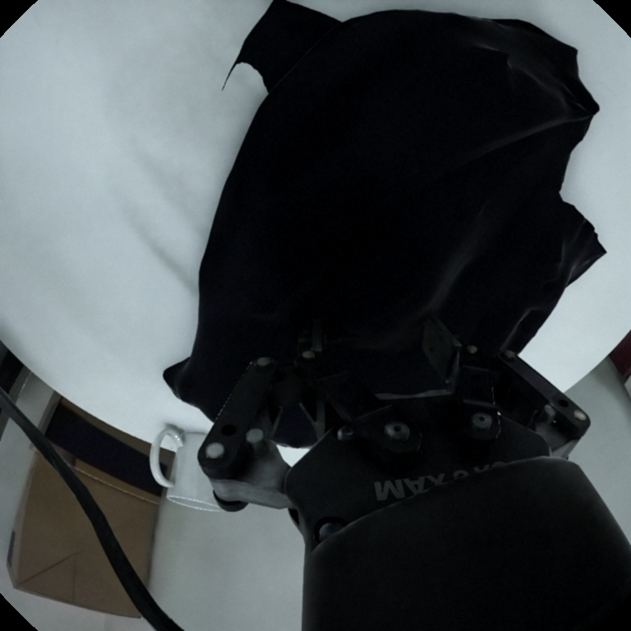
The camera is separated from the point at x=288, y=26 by 8.4 centimetres.
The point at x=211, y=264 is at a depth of 16.2 centimetres.
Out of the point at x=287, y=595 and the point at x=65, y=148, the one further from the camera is the point at x=287, y=595.
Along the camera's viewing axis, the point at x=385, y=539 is 3.5 centimetres out.
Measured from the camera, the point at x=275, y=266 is 13.4 centimetres away.
